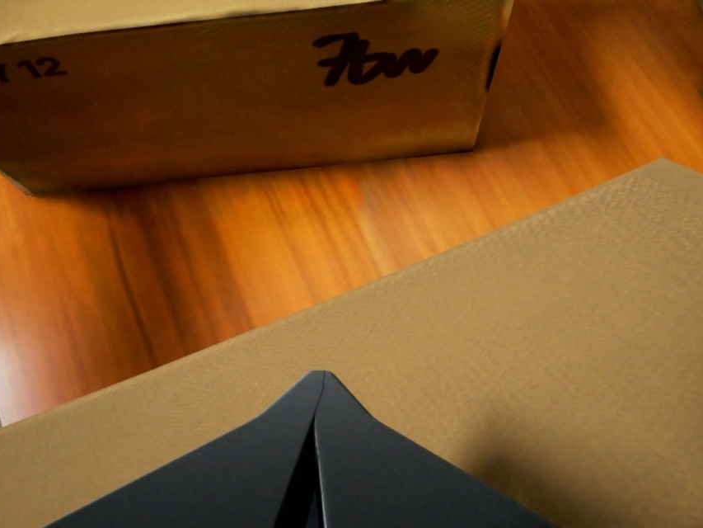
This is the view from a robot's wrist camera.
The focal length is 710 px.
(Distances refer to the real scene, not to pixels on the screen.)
As the crow flies, point (531, 376) to point (26, 87) is 29 cm.
The camera sees point (467, 212) at a depth of 45 cm.
The depth of point (586, 526) is 14 cm.
Point (26, 87) lies at roughly 35 cm from the camera.
